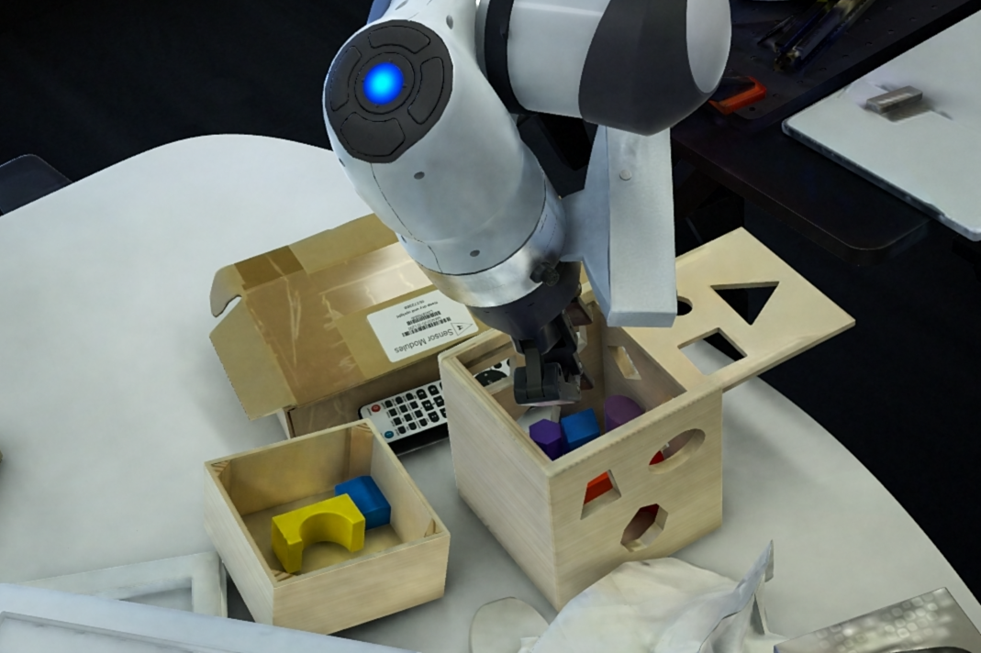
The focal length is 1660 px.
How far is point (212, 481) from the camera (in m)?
1.16
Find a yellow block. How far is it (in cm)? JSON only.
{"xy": [345, 519], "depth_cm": 117.9}
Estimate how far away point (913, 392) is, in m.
2.28
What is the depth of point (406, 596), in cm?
114.9
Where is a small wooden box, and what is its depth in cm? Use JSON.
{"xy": [236, 512], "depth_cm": 113.6}
